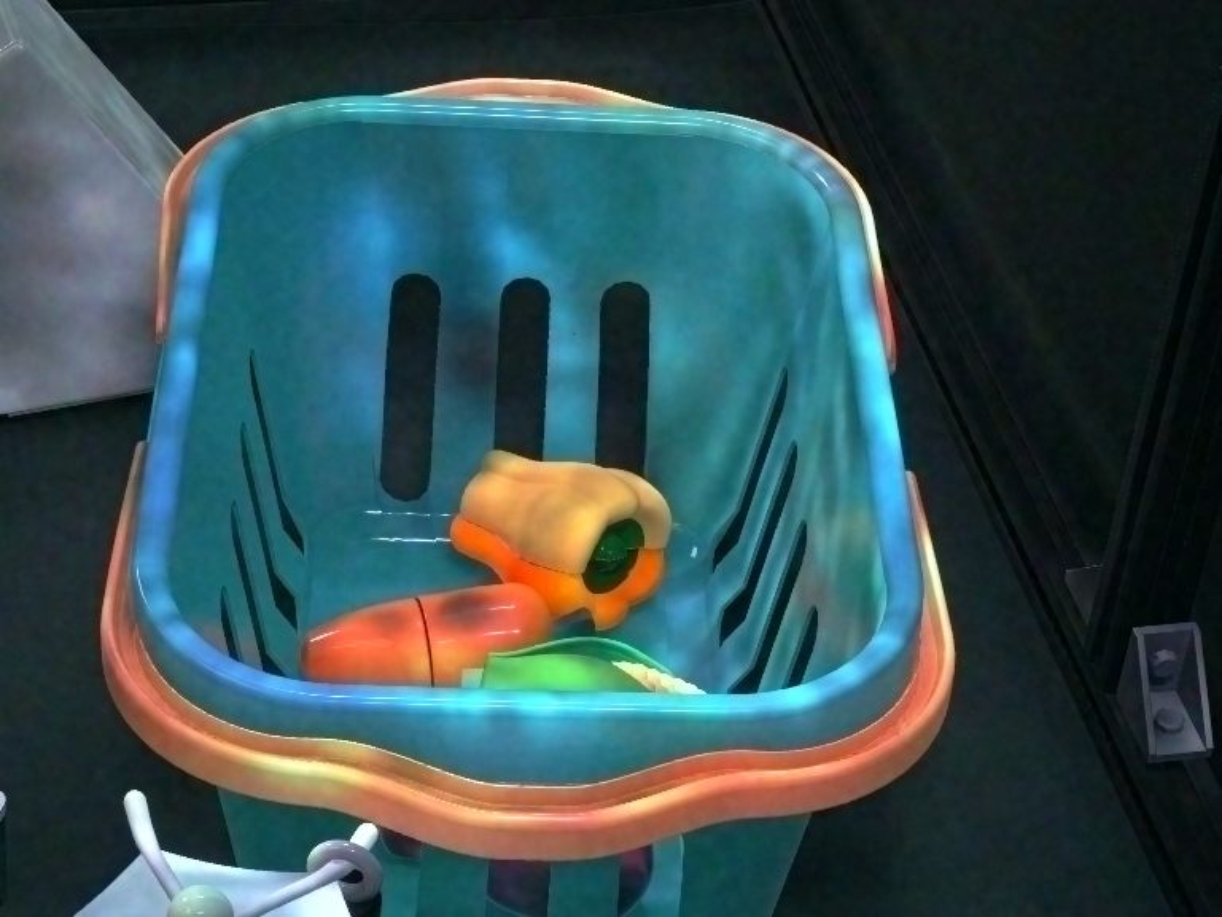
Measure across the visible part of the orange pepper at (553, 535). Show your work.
Actual span ≈ 6.1 cm
Edge pixels: (459, 511), (663, 563)
Span in pixels = √((663 − 459)² + (563 − 511)²) = 211 px
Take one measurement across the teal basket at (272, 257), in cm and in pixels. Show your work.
Actual span ≈ 18.4 cm
Edge pixels: (124, 497), (921, 497)
Span in pixels = 921 − 124 = 797 px
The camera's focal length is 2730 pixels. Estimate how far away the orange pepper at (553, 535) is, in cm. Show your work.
Depth = focal length × actual span / span in pixels = 2730 × 6.1 / 211 = 78.9 cm
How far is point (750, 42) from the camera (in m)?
1.050
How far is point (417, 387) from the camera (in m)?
0.872
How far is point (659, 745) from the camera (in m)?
0.584
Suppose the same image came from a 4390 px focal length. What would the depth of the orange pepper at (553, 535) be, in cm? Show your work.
Depth = focal length × actual span / span in pixels = 4390 × 6.1 / 211 = 126.9 cm
